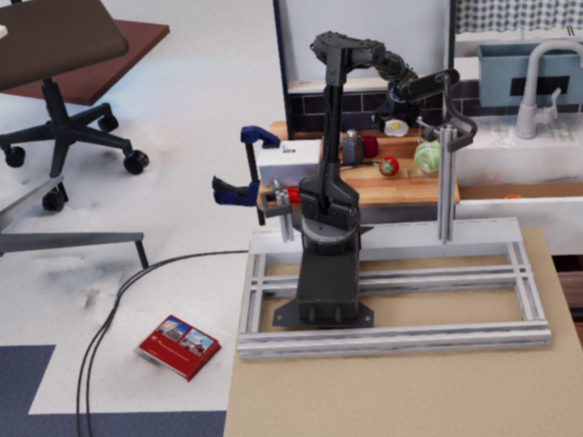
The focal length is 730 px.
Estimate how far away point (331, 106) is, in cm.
112.0
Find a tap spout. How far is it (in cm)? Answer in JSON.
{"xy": [532, 93], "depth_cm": 148.5}
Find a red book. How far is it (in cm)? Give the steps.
Pixel: (179, 338)
Endpoints: (167, 366), (193, 327)
Size in pixels = sqrt((193 - 167)^2 + (366 - 327)^2) = 47 px
Physical size ≈ 11.4 cm
Distance = focal length * physical size / size in pixels = 730 * 11.4 / 47 = 177.1 cm
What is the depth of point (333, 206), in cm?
116.8
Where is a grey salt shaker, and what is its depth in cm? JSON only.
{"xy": [351, 143], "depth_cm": 146.6}
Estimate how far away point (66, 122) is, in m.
2.340
